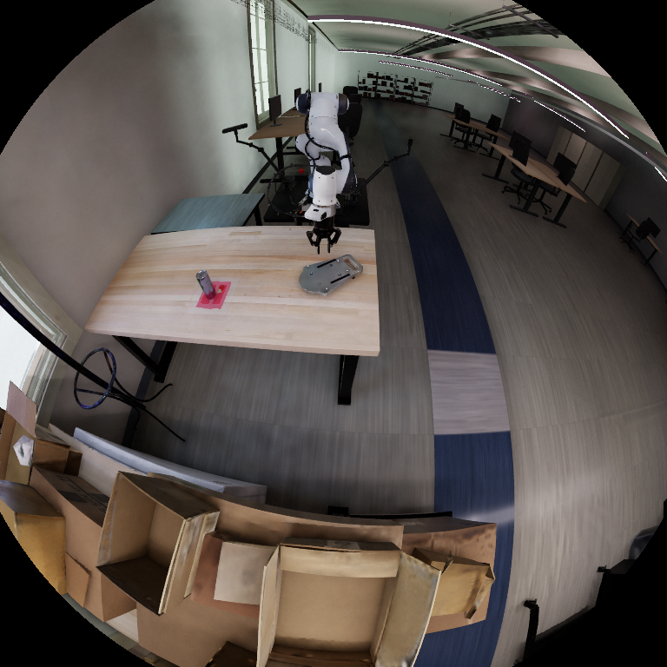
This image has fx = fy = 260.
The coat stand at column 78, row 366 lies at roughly 74cm from the camera.
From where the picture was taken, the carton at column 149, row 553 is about 40cm away.
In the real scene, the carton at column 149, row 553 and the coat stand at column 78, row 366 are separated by 83cm, point to point.
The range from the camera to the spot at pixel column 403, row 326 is 188cm.
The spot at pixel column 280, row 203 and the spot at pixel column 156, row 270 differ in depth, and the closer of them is the spot at pixel column 156, row 270.
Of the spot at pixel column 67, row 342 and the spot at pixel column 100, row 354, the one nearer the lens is the spot at pixel column 67, row 342.
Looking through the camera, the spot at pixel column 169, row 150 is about 134cm away.
